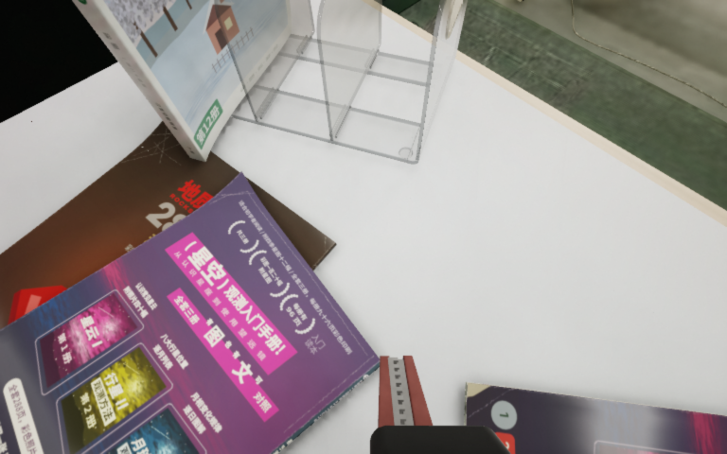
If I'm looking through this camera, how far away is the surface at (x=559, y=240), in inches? Close to 11.1in.
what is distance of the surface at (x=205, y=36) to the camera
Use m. The surface at (x=205, y=36) sits about 0.286m away.
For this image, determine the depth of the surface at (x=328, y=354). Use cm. The surface at (x=328, y=354) sits about 24.1cm away.
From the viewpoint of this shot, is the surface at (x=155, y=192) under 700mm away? Yes
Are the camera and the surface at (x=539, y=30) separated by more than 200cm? No
